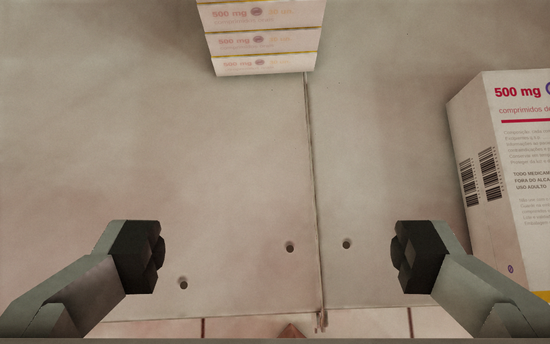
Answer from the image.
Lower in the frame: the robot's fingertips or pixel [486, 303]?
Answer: pixel [486, 303]
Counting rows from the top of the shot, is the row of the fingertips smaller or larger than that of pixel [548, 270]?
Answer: smaller
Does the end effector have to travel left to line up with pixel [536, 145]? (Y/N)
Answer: N
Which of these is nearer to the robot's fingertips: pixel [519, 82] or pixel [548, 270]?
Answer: pixel [548, 270]
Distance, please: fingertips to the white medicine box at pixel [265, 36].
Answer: around 137 mm
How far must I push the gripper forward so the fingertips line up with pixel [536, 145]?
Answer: around 77 mm
